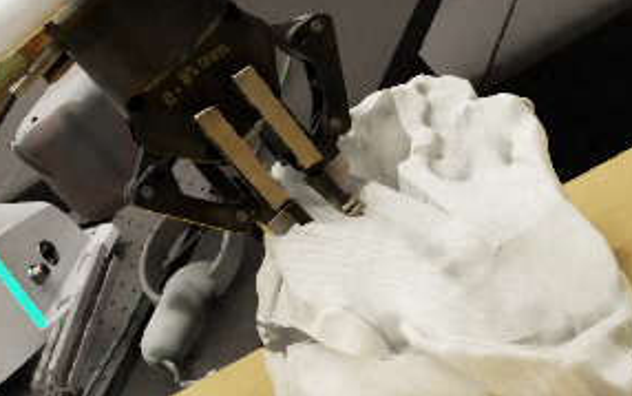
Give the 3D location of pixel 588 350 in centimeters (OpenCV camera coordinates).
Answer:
(12.5, 7.0, 96.4)

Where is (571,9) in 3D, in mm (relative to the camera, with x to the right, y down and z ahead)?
(310, -228, 2565)

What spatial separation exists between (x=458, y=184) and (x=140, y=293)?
0.679 metres

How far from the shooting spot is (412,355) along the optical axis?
98.1cm

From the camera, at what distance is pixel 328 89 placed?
1012 mm

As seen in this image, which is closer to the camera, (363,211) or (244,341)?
(363,211)

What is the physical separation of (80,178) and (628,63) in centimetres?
112.5

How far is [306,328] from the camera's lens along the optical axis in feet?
3.303

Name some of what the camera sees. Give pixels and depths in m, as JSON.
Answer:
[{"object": "controller", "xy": [164, 332], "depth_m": 1.491}]

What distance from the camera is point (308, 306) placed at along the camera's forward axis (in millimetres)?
1001

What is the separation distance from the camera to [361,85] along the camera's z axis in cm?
173.5

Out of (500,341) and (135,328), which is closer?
(500,341)

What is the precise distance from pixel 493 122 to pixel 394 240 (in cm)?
8.3

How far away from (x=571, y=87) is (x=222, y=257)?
1.023 metres

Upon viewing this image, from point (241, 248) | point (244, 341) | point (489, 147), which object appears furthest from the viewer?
point (241, 248)

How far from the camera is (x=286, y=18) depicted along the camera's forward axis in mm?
2065

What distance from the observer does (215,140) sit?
3.250ft

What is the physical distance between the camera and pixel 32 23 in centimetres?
91.2
